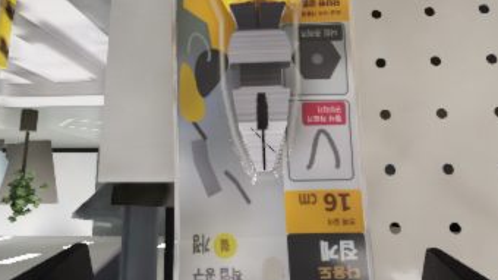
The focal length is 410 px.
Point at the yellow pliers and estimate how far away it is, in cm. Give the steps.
Location: (264, 129)
Endpoints: (172, 92), (358, 91)
Span in pixels = √((358 − 172)² + (92 − 91)²) = 186 px
Physical span ≈ 7.1 cm
Distance from the camera = focal length × physical span / span in pixels = 410 × 7.1 / 186 = 15.7 cm
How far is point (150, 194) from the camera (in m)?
0.270
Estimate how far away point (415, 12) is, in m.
0.233
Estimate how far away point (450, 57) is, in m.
0.225
